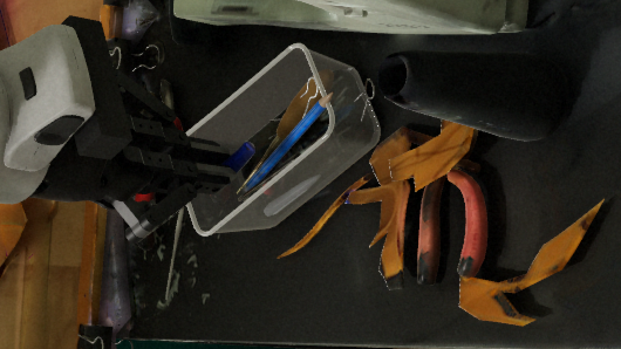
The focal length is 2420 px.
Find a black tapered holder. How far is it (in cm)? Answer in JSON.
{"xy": [514, 77], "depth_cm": 149.0}
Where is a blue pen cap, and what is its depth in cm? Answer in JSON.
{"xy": [236, 162], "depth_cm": 166.7}
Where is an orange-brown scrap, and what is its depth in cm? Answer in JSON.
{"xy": [441, 149], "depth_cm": 156.5}
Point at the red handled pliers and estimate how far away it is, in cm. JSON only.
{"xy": [478, 233], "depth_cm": 154.5}
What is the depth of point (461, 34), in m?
1.596
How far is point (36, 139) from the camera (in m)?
1.508
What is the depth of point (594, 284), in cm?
149.4
